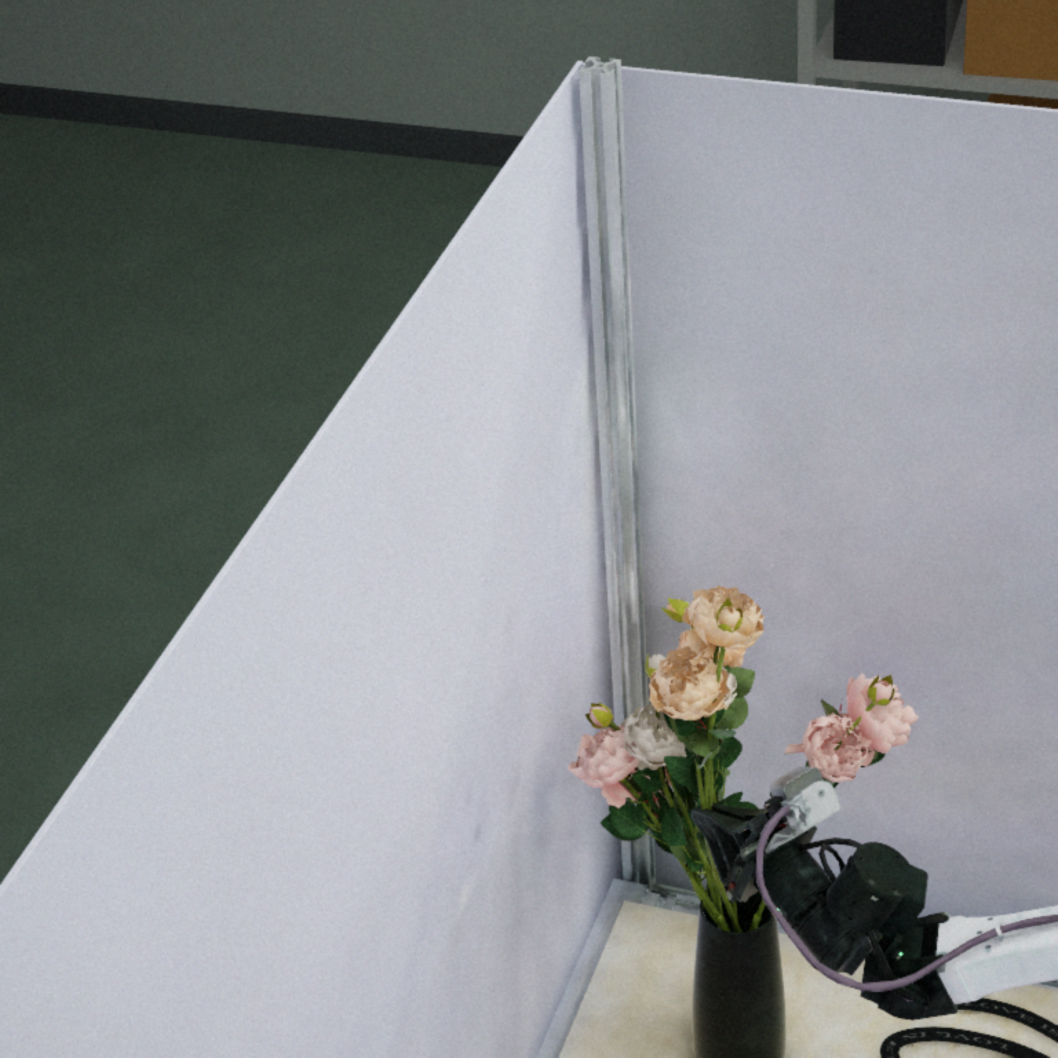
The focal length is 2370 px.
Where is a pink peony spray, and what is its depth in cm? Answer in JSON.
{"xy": [827, 741], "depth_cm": 220.9}
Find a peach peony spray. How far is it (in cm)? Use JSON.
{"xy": [682, 672], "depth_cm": 210.3}
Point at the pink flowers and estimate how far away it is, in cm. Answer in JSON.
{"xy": [624, 785], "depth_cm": 227.4}
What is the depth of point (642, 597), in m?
2.423
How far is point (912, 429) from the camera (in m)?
2.196
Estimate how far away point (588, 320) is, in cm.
222.2
